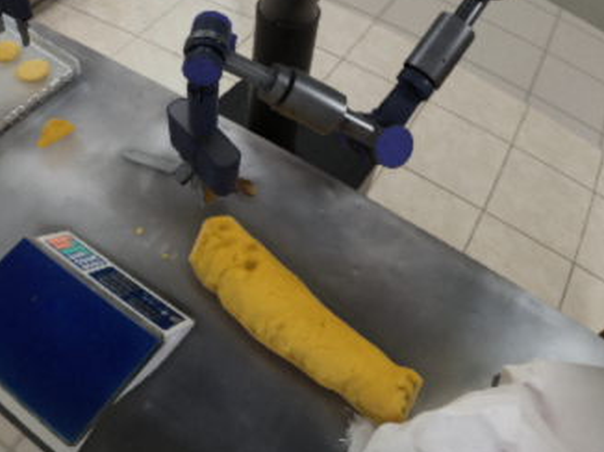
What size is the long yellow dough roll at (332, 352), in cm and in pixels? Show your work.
Physical size ≈ 49.2 cm
Edge pixels: (196, 238), (407, 415)
Size in pixels = √((407 − 196)² + (415 − 238)²) = 275 px
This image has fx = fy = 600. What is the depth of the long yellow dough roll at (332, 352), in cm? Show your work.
Distance = focal length × physical size ÷ size in pixels = 600 × 49.2 ÷ 275 = 107.3 cm
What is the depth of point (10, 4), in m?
1.215
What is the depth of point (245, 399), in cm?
100.5
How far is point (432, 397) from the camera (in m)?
1.013
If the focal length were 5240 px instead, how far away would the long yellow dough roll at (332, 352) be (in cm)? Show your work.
Distance = focal length × physical size ÷ size in pixels = 5240 × 49.2 ÷ 275 = 937.5 cm
